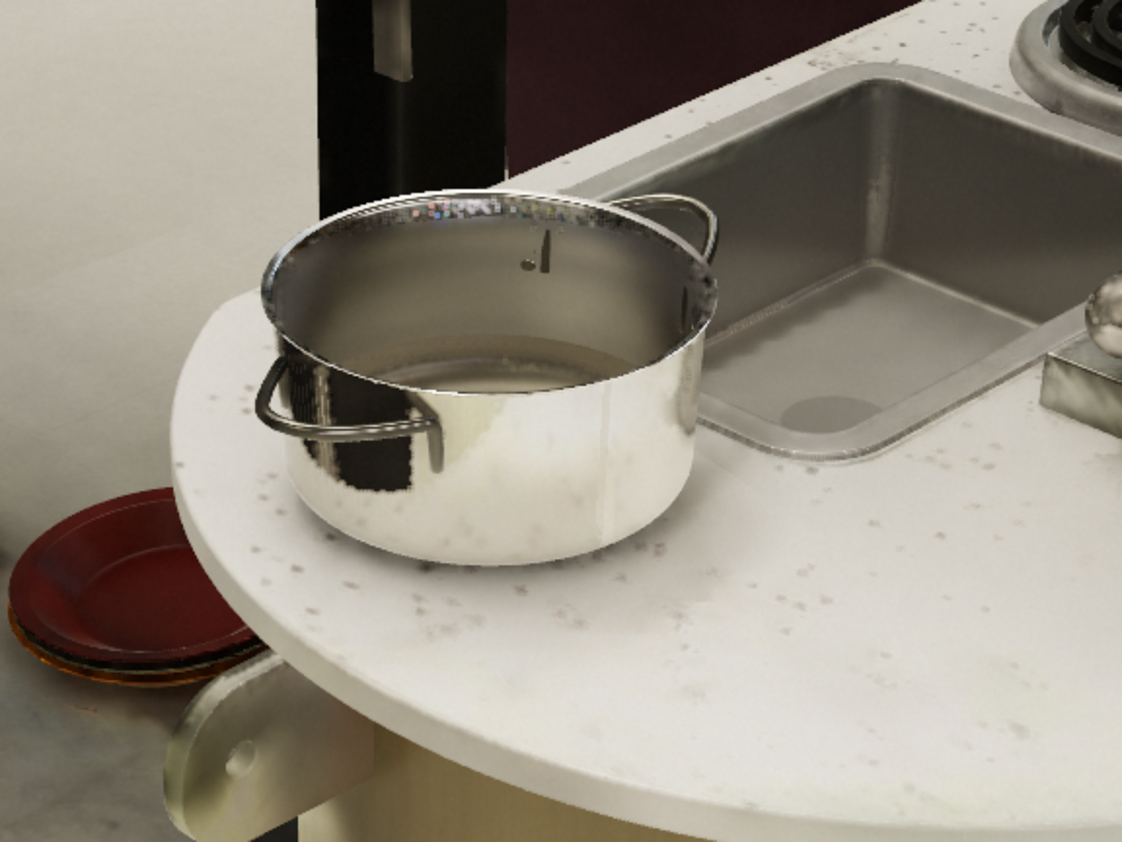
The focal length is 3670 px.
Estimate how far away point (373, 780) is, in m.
1.25
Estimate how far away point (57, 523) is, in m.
2.16
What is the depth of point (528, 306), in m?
1.10
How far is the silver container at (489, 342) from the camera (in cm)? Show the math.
Real span ≈ 11.9 cm
Edge pixels: (269, 371), (698, 382)
Span in the image = √((698 - 269)² + (382 - 371)²) = 429 px
Depth = focal length · real span / span in the image = 3670 · 11.9 / 429 = 101.8 cm
